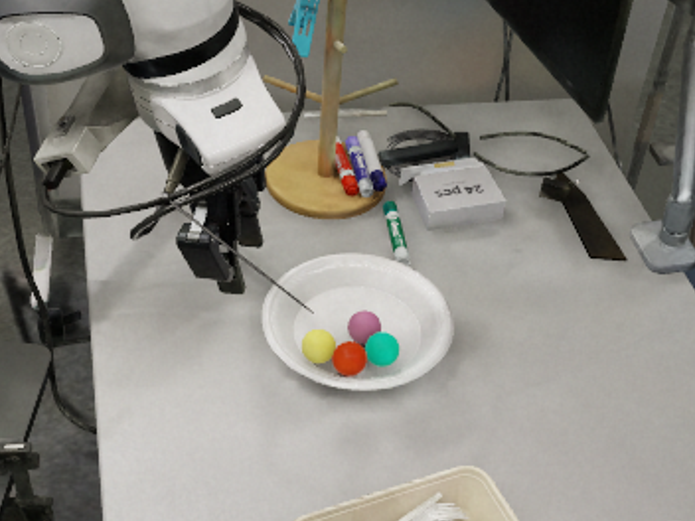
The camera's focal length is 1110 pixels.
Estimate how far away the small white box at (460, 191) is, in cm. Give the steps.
Physical size ≈ 11.5 cm
Edges: (415, 199), (497, 186)
Apparent size = √((497 - 415)² + (199 - 186)²) = 83 px
Depth = focal length · physical size / apparent size = 1110 · 11.5 / 83 = 153.8 cm
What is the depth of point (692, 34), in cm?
145.1
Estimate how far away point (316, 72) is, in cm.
225.6
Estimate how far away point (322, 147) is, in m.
1.485
